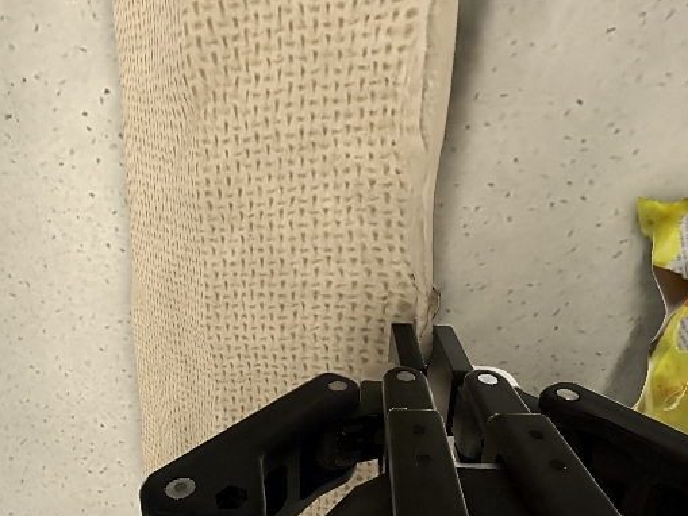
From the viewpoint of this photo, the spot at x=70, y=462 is 10.9 in away.
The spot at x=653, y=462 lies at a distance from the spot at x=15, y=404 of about 12.5 in.
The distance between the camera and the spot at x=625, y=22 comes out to 8.8 in.
